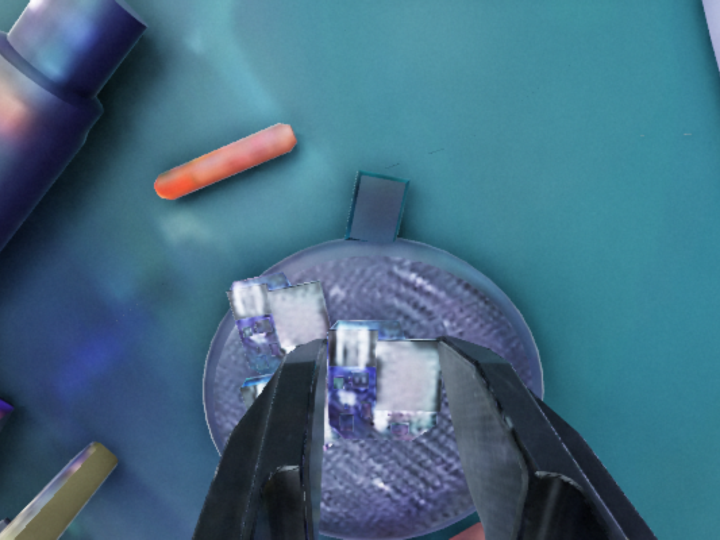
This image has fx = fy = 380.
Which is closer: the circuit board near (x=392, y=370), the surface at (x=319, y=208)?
Of the two, the circuit board near (x=392, y=370) and the surface at (x=319, y=208), the one nearest the camera is the circuit board near (x=392, y=370).
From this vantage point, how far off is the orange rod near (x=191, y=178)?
The photo places the orange rod near (x=191, y=178) at a depth of 11.5 cm.
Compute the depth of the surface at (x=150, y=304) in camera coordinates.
The camera is separated from the surface at (x=150, y=304) by 13.4 cm.
